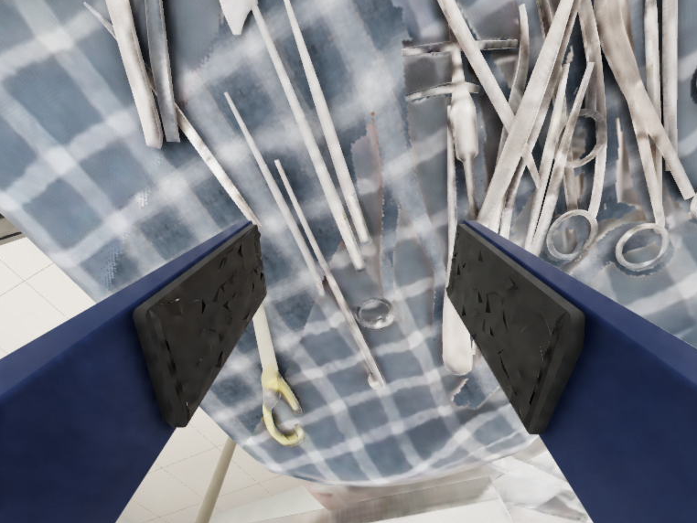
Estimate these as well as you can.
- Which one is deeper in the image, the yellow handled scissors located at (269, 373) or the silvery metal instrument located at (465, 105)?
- The yellow handled scissors
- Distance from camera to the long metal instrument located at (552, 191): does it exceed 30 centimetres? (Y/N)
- N
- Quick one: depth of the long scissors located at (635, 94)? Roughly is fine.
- About 14 centimetres
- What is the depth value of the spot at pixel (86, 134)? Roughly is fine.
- About 15 centimetres
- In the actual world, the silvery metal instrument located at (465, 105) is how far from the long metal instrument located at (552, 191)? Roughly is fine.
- About 7 centimetres
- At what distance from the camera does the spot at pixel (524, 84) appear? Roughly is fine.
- About 13 centimetres
